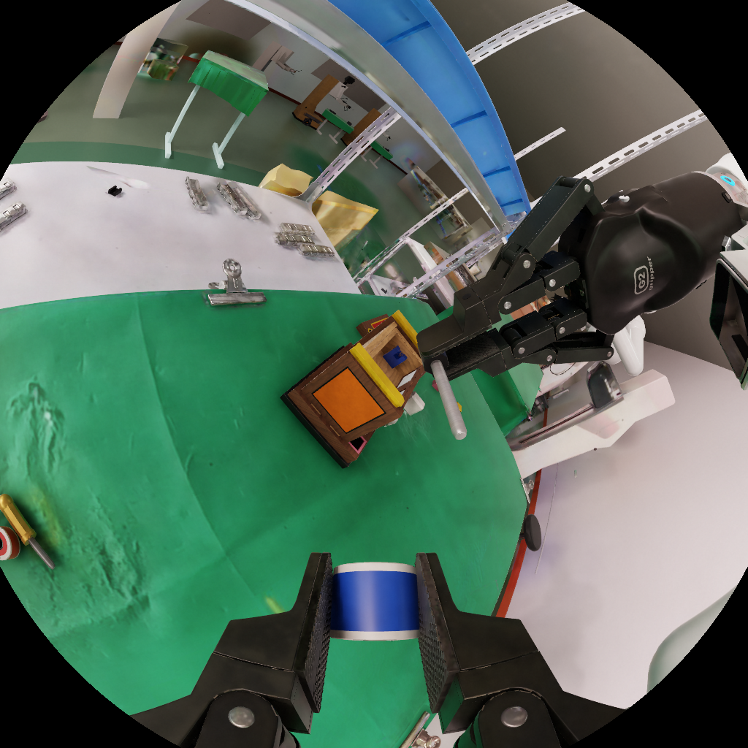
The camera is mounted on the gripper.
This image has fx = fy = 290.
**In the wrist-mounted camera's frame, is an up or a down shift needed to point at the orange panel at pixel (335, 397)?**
up

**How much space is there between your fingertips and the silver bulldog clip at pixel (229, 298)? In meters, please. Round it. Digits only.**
0.31

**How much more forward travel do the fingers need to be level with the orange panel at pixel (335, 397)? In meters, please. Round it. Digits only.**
0.20

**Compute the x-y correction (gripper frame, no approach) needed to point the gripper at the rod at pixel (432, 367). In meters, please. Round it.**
right: 0.03, up: 0.05

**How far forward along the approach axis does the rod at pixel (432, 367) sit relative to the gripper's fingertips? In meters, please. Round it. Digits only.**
0.08

